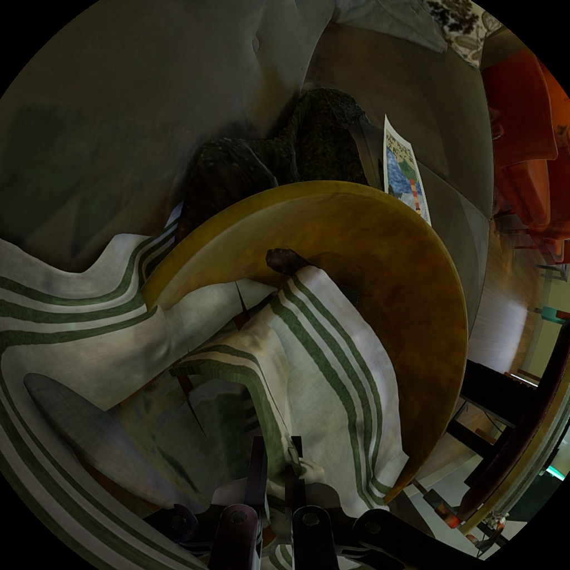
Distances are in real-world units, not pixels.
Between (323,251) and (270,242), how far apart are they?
0.177 feet

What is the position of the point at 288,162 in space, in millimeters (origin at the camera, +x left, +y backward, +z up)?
(-3, -196, 113)

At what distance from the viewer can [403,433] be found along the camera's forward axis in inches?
7.60

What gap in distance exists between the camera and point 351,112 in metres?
0.25

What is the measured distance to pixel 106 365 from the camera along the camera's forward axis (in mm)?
62

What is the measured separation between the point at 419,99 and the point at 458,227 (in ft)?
0.89

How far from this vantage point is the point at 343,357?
0.17 meters

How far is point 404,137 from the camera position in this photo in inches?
12.64

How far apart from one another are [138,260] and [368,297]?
20.7 cm

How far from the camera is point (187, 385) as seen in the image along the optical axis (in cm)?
16.4

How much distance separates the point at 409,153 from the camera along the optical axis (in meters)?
0.26

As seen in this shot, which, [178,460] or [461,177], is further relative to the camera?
[461,177]

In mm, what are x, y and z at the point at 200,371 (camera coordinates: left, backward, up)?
(23, -58, -24)

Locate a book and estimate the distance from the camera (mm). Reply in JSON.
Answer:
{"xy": [404, 161], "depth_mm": 244}

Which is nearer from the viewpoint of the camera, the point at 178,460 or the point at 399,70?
the point at 178,460

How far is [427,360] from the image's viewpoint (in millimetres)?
206

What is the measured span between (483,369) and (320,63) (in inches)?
30.72

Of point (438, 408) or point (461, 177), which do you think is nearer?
point (438, 408)
